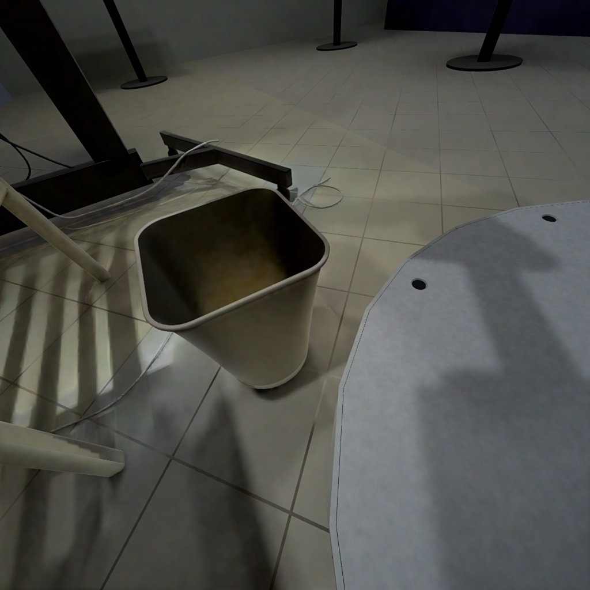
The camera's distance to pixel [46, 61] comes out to 61.1 cm.
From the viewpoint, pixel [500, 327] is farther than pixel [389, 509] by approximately 5.3 cm.
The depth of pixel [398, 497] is 11.8 cm.
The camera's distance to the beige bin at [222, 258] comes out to 40.2 cm.
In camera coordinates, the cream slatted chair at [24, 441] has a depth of 26.2 cm.
